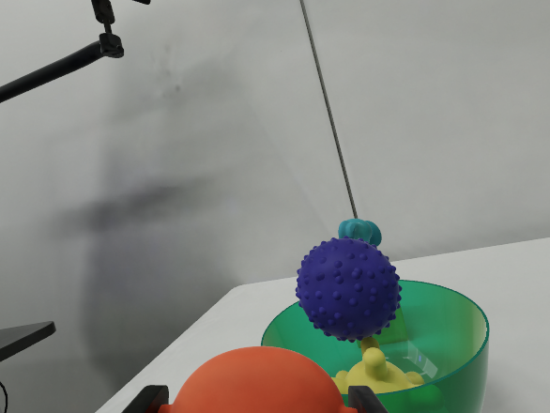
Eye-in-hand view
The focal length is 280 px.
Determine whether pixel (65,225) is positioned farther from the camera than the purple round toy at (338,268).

yep

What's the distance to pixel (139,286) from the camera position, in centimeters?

77.1 centimeters

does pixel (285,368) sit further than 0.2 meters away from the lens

nope

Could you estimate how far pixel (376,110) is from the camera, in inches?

21.6 inches

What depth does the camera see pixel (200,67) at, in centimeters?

64.5 centimeters

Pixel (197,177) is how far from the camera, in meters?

0.679 meters

